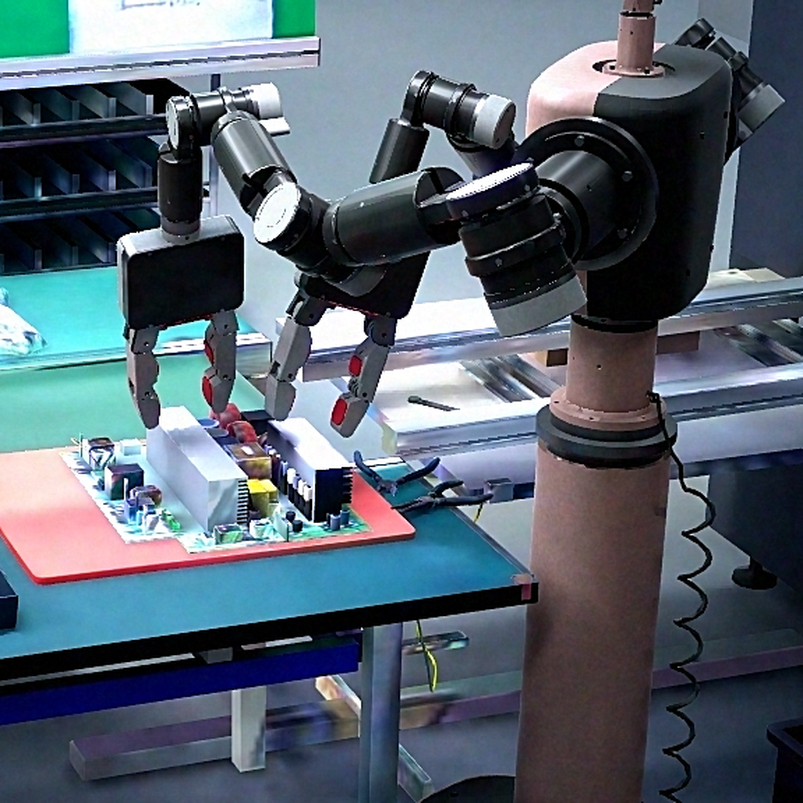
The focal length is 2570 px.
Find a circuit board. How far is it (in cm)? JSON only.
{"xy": [215, 492], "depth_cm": 303.2}
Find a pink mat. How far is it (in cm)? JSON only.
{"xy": [16, 490], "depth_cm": 316.6}
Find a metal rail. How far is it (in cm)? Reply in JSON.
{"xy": [476, 435], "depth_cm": 340.6}
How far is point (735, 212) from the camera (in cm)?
447.6
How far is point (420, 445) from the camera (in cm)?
338.0
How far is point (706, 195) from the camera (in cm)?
286.7
